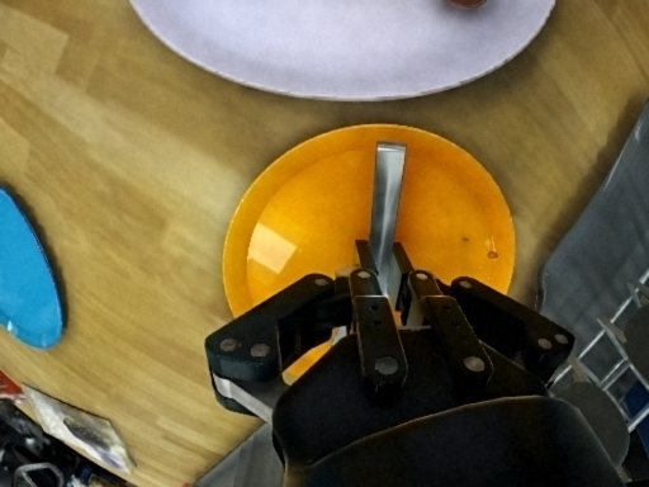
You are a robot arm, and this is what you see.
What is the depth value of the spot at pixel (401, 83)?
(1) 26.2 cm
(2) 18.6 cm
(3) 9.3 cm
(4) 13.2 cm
4
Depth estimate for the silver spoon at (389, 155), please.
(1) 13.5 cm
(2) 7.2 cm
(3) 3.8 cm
1
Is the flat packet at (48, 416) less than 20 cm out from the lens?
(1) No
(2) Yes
1
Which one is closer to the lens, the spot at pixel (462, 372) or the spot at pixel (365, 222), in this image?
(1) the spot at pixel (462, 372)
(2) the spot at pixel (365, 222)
1
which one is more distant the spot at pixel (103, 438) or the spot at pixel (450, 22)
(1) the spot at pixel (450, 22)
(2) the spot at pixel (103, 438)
2
